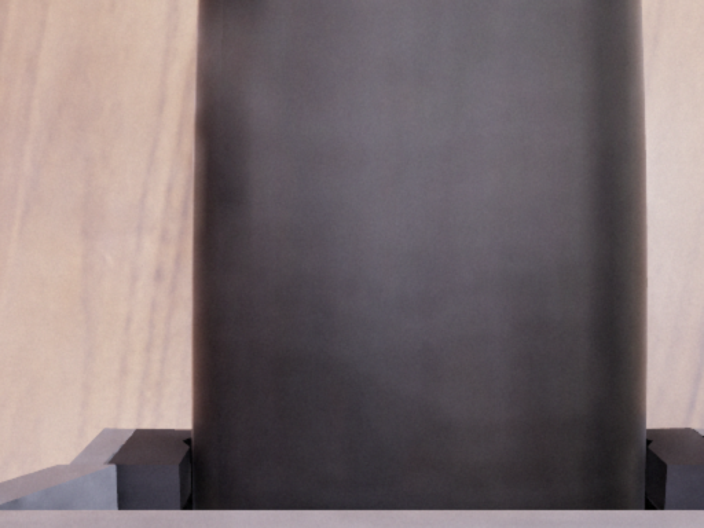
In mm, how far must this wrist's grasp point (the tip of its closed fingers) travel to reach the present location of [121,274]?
132

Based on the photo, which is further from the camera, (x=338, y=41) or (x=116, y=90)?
(x=116, y=90)

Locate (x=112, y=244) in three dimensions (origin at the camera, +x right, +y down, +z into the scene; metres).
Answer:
(-0.070, -0.006, 0.222)

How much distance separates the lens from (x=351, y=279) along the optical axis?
0.095 meters

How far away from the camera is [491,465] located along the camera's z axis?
0.095 meters

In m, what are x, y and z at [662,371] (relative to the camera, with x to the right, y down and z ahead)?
(0.089, 0.031, 0.219)

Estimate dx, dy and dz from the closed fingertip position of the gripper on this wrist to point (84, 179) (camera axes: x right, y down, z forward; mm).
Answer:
(-87, -57, 103)

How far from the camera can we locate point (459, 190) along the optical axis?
0.095 m

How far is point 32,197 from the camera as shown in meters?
0.222

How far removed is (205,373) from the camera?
0.101 meters

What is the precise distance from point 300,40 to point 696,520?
2.70 inches

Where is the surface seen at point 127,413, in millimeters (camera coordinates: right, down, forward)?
(-66, 44, 223)

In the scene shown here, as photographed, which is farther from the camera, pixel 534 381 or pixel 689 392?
pixel 689 392

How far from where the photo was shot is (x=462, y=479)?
9.5 cm

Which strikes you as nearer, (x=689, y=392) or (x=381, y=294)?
(x=381, y=294)

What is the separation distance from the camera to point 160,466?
0.099 meters

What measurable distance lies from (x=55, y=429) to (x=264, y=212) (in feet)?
0.520

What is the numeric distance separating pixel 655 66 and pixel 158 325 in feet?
0.528

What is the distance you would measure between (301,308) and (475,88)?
0.115ft

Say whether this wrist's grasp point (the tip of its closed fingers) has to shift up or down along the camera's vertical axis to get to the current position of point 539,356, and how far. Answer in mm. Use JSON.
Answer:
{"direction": "up", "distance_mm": 21}

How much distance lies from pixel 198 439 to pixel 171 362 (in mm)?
124

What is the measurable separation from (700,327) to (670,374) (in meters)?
0.016

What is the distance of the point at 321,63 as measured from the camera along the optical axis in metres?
0.095

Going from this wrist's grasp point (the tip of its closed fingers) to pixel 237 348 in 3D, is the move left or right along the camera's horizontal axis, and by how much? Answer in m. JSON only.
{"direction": "left", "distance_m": 0.024}

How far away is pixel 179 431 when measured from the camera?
4.40 inches
